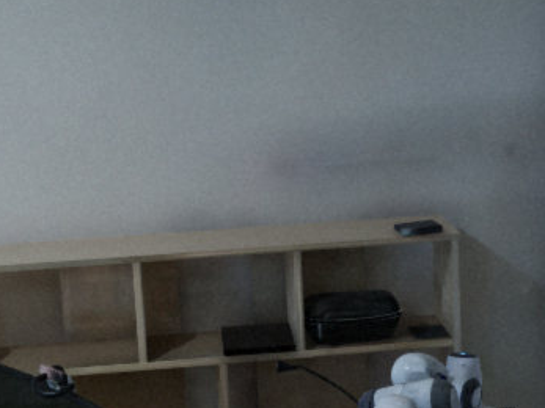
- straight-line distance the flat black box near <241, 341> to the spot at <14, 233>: 0.66 meters.
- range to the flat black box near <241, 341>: 3.73 meters.
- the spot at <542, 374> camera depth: 4.06 meters.
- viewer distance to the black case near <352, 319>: 3.68 meters.
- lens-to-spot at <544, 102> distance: 3.92 meters.
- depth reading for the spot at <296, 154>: 3.88 meters.
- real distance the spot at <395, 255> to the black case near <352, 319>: 0.34 meters.
